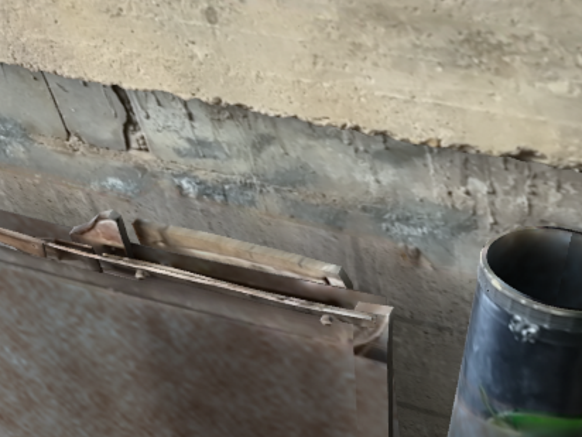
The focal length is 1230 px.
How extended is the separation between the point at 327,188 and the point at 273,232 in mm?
136

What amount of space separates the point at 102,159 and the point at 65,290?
0.597 ft

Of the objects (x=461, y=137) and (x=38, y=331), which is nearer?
(x=461, y=137)

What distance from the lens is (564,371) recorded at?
1230 mm

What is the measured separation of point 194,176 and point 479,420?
1.615 ft

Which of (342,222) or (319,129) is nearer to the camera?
(319,129)

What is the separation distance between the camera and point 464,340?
1.573 m

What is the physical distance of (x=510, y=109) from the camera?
1156 mm

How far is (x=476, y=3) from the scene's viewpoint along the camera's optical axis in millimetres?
1082

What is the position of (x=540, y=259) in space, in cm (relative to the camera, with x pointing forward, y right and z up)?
(136.2, 27.6, -4.5)

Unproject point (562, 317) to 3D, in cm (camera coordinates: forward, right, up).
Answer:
(120.4, 26.6, -9.7)

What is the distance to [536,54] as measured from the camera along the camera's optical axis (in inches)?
43.18

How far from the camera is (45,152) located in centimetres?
165.9

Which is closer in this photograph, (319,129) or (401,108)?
(401,108)

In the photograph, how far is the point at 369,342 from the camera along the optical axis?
4.605 feet

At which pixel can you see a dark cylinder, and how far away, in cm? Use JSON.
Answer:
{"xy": [558, 379], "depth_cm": 123.5}

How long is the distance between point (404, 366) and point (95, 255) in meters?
0.464

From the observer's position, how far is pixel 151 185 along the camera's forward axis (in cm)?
161.6
